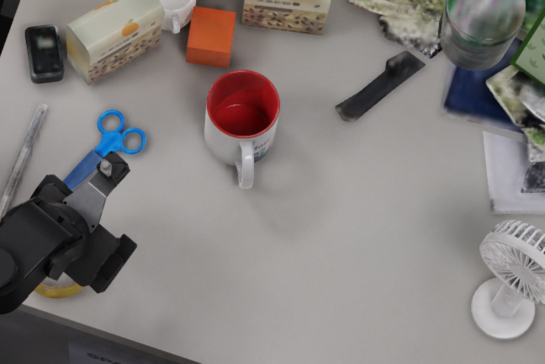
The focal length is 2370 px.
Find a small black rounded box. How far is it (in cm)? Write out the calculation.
Pixel: (46, 67)
Opposite edges: (40, 25), (48, 82)
Size in pixels = √((48 − 40)² + (82 − 25)²) = 58 px
Real size ≈ 6.8 cm
Depth = focal length × real size ÷ size in pixels = 2370 × 6.8 ÷ 58 = 277.9 cm
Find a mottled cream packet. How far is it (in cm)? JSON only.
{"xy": [495, 86], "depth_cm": 274.4}
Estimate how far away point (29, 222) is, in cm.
242.7
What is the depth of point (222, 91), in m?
2.69
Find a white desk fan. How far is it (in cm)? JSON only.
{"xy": [515, 239], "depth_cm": 248.3}
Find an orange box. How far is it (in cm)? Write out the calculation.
Pixel: (217, 41)
Opposite edges: (206, 65), (214, 9)
Size in pixels = √((214 − 206)² + (65 − 9)²) = 57 px
Real size ≈ 6.8 cm
Depth = focal length × real size ÷ size in pixels = 2370 × 6.8 ÷ 57 = 282.7 cm
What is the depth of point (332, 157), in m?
2.73
